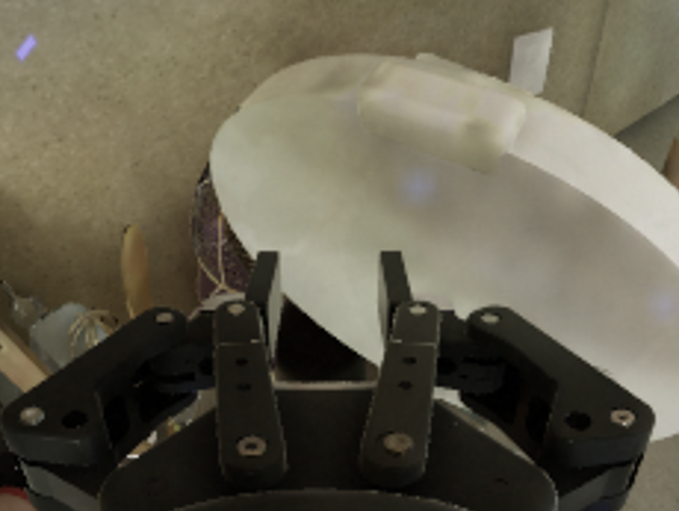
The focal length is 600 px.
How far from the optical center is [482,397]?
0.155m

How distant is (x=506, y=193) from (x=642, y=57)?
817 mm

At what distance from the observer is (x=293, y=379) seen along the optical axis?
1.600ft

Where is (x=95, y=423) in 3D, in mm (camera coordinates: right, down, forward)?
(-48, 35, 110)

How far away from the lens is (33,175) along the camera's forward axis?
407 mm

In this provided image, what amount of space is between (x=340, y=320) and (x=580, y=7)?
531 millimetres

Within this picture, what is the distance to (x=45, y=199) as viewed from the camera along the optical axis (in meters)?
0.426

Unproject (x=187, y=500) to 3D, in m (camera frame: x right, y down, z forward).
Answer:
(-0.026, 0.044, 0.097)

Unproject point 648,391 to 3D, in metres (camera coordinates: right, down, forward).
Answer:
(0.130, 0.062, 0.228)

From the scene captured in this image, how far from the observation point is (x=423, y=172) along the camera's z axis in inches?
7.32

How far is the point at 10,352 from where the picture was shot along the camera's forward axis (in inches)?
14.24

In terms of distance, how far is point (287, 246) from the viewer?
307 millimetres

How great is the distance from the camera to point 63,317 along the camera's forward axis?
42.5 cm

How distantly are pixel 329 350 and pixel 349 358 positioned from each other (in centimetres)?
2.3

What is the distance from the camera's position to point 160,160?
46.5 cm
